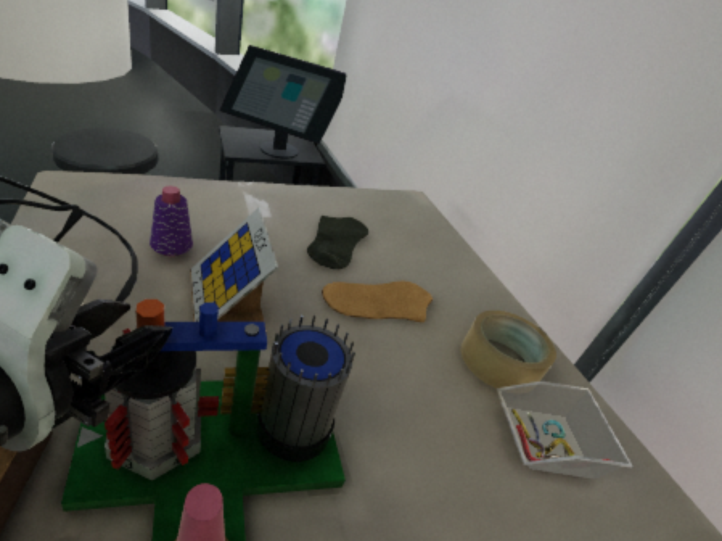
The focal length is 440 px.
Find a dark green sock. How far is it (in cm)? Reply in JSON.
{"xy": [335, 237], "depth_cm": 79.8}
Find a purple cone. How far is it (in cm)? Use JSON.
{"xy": [172, 218], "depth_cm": 64.0}
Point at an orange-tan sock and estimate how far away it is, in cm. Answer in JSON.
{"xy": [397, 297], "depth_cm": 68.9}
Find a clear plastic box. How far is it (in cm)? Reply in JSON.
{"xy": [545, 403], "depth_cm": 54.6}
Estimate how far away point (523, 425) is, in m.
0.525
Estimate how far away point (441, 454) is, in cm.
48.5
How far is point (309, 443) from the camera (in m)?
0.425
